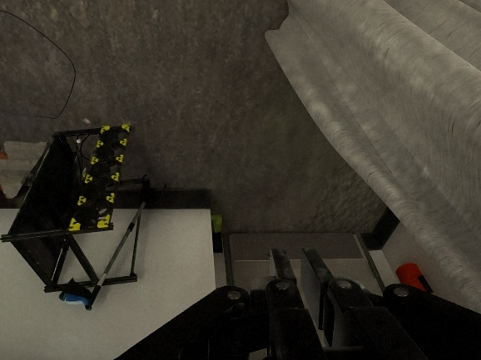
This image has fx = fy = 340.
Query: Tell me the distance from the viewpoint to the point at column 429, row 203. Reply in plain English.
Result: The depth is 49.9 cm.
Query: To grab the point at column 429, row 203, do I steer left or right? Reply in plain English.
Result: Confirmed: right.
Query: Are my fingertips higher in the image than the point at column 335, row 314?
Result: Yes.
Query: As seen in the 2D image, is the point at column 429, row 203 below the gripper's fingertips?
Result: No.
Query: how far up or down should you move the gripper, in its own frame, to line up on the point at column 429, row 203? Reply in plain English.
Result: Shift 5.2 cm down.
